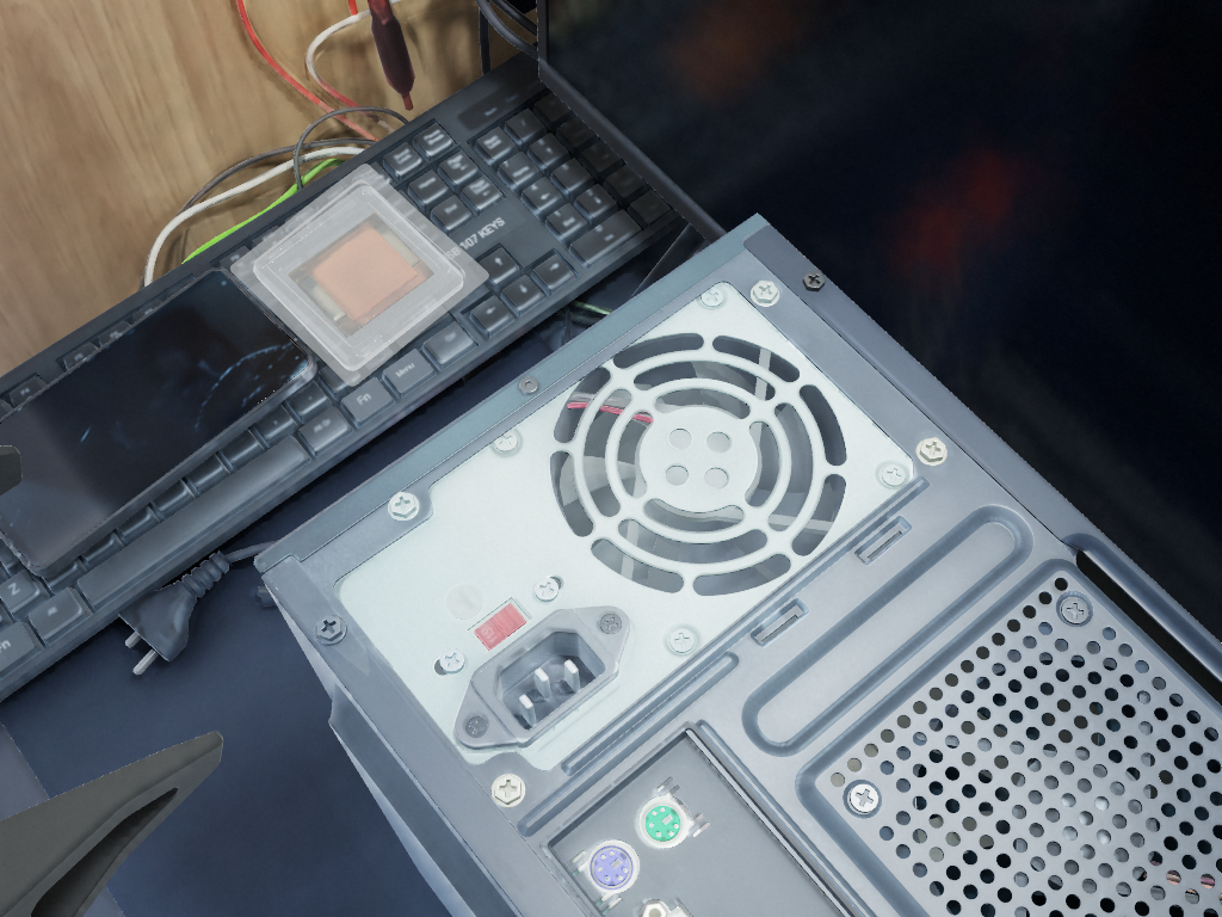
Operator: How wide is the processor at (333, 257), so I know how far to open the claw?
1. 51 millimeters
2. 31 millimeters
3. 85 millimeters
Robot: 3
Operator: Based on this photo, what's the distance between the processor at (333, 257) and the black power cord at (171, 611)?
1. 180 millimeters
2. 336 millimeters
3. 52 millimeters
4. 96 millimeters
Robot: 1
